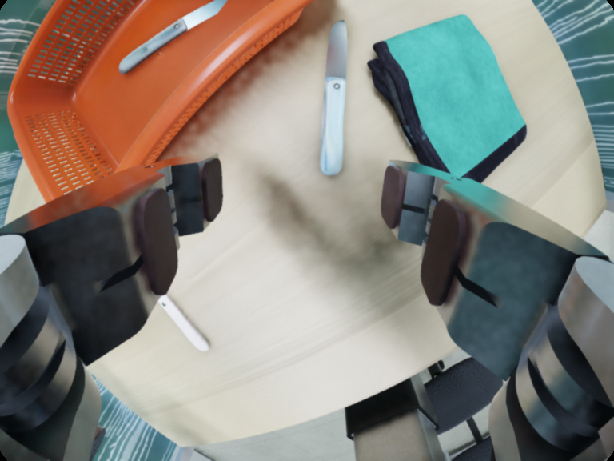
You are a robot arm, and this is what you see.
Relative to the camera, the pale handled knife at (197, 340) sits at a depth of 32 centimeters.
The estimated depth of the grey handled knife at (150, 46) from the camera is 21 centimeters.
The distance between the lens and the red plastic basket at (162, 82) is 23 centimeters.
